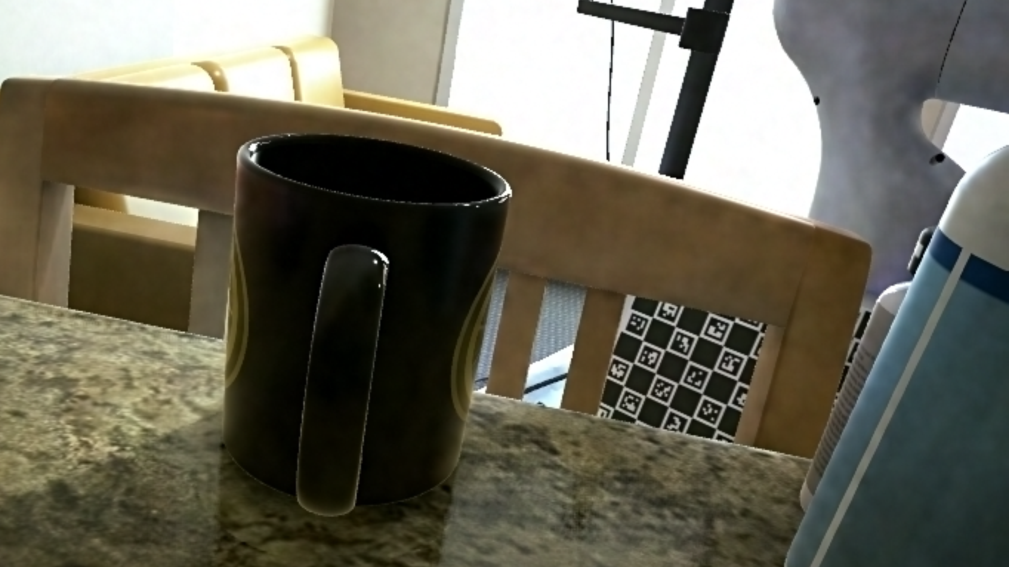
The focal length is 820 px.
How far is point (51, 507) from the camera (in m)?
0.235
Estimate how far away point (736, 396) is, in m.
0.619
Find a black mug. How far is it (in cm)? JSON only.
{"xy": [341, 351], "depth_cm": 19.5}
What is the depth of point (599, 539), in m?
0.262
